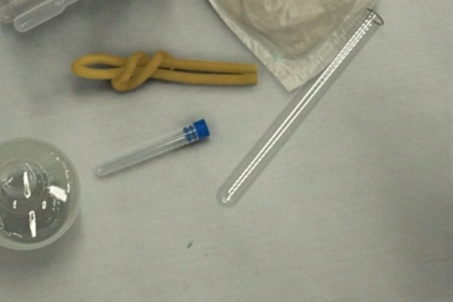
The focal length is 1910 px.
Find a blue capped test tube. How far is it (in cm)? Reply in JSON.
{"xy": [110, 165], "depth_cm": 134.4}
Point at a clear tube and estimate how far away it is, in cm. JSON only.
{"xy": [366, 23], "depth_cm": 136.4}
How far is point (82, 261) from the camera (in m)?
1.334
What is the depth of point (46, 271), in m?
1.332
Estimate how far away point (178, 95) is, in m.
1.371
